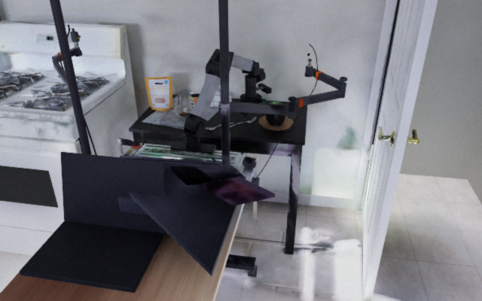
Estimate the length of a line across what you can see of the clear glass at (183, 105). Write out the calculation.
True size ~ 12.6 cm
Edges: (183, 95), (183, 118)
Size in pixels = 118 - 95 = 23 px
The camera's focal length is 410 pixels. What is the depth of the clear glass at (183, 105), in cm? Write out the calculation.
Depth = focal length * true size / size in pixels = 410 * 12.6 / 23 = 224.6 cm
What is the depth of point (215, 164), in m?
1.520
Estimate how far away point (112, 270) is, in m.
1.226
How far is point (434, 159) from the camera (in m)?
2.989
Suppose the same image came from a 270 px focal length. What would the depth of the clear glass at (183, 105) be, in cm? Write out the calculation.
Depth = focal length * true size / size in pixels = 270 * 12.6 / 23 = 147.9 cm
